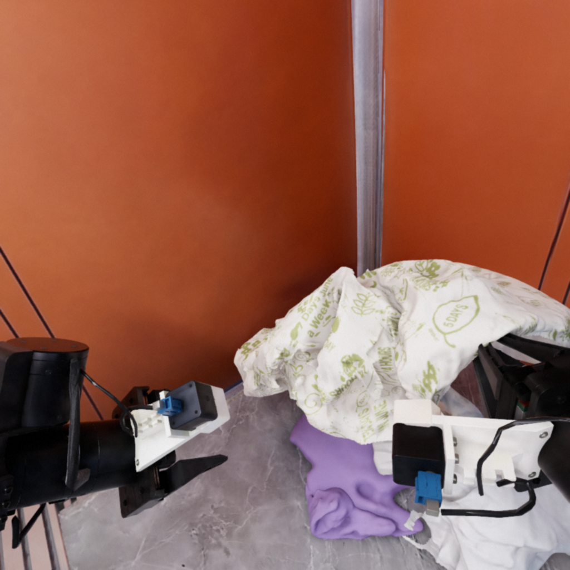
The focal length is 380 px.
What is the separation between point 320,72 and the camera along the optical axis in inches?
24.71

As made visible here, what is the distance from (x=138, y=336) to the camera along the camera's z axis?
610 mm

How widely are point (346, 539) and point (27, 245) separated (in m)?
0.545

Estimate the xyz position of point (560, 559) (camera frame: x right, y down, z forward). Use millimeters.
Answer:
(320, 319, 441)

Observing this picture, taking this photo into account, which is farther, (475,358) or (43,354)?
(475,358)

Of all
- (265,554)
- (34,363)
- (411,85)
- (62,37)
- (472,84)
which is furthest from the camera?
(411,85)

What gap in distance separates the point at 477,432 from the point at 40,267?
514 millimetres

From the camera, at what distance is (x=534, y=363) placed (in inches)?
18.15

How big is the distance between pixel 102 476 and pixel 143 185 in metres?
0.365

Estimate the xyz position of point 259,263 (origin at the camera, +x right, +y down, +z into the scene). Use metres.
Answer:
(-0.048, -0.041, 0.700)

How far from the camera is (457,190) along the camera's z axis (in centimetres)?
65.5

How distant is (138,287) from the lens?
57.8cm

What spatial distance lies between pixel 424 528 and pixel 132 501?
367 millimetres

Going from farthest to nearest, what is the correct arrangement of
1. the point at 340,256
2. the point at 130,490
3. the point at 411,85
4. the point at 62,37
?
the point at 340,256
the point at 411,85
the point at 62,37
the point at 130,490

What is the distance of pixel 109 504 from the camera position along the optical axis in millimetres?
565

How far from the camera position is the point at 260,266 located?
0.704 metres

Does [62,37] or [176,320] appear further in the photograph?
[176,320]

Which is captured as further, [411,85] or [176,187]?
[411,85]

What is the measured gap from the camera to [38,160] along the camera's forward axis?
442 millimetres

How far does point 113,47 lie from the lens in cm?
44.5

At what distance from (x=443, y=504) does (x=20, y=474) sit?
42.1 centimetres

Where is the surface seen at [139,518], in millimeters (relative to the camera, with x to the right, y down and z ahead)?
(-206, 332, 541)

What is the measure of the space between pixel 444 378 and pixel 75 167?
47.3 centimetres
